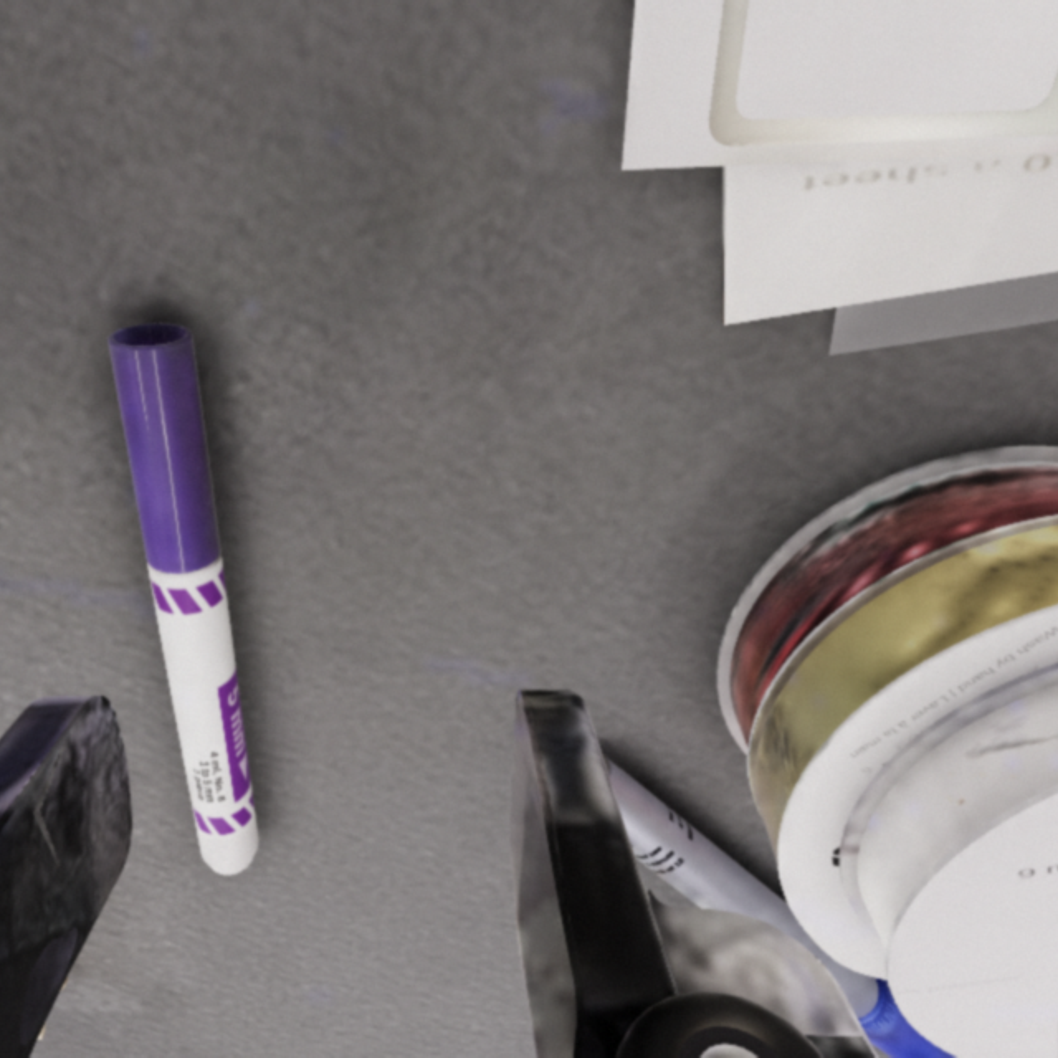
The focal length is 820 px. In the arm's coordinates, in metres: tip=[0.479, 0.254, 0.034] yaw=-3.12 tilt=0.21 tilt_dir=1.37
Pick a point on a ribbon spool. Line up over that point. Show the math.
Ribbon spool: pixel (893, 630)
Going straight down, the gripper lands at: (385, 454)
Offset right in the picture ≈ 0.085 m
Offset up in the picture ≈ -0.012 m
Picture right, in the arm's axes = (cos(yaw), sin(yaw)) = (cos(-3.12), sin(-3.12)) = (-1.000, -0.022)
Picture up, in the arm's axes = (-sin(yaw), cos(yaw)) = (0.022, -1.000)
Move = offset right × picture right + offset up × picture up = 0.085 × (-1.000, -0.022) + (-0.012) × (0.022, -1.000) = (-0.085, 0.010) m
Target = tip + move = (0.479, 0.254) + (-0.085, 0.010) = (0.394, 0.264) m
Length of the move = √((-0.085)² + 0.010²) = 0.086 m
Lined up before moving (within 0.02 m)? 0.086 ≥ 0.02, so no
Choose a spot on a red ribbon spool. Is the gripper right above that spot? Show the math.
Red ribbon spool: pixel (832, 544)
Going straight down, the gripper lands at: (385, 454)
Offset right in the picture ≈ 0.087 m
Offset up in the picture ≈ -0.014 m
Picture right, in the arm's axes = (cos(yaw), sin(yaw)) = (cos(-3.12), sin(-3.12)) = (-1.000, -0.022)
Picture up, in the arm's axes = (-sin(yaw), cos(yaw)) = (0.022, -1.000)
Move = offset right × picture right + offset up × picture up = 0.087 × (-1.000, -0.022) + (-0.014) × (0.022, -1.000) = (-0.087, 0.012) m
Target = tip + move = (0.479, 0.254) + (-0.087, 0.012) = (0.392, 0.266) m
Length of the move = √((-0.087)² + 0.012²) = 0.088 m
Lined up (within 0.02 m)? 0.088 ≥ 0.02, so no
